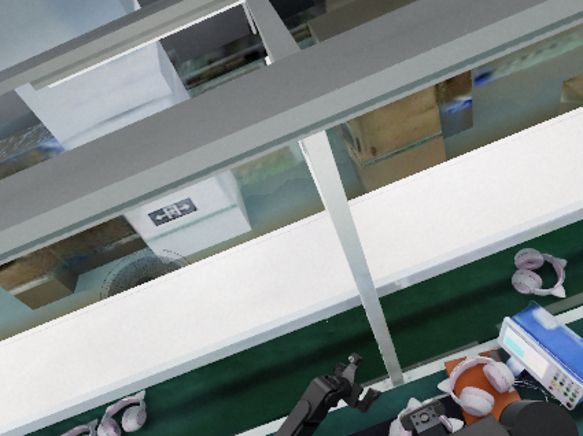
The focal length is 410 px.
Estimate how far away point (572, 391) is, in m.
1.140
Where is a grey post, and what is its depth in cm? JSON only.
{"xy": [353, 257], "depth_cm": 95.5}
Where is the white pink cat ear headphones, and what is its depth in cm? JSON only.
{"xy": [469, 396], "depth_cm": 124.9}
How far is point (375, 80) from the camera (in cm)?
42.4
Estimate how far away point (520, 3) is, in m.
0.422
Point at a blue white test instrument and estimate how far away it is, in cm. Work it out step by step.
Position in the image: (541, 355)
Edges: (535, 377), (572, 330)
Apparent size = √((572 − 535)² + (377 − 330)²) = 60 px
Real size ≈ 18.3 cm
Distance from the camera = focal length × real size / apparent size = 410 × 18.3 / 60 = 125.0 cm
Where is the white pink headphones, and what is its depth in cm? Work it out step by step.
Position in the image: (526, 265)
Edges: (517, 270), (564, 274)
Apparent size = √((564 − 517)² + (274 − 270)²) = 47 px
Real size ≈ 17.1 cm
Distance from the camera = focal length × real size / apparent size = 410 × 17.1 / 47 = 149.2 cm
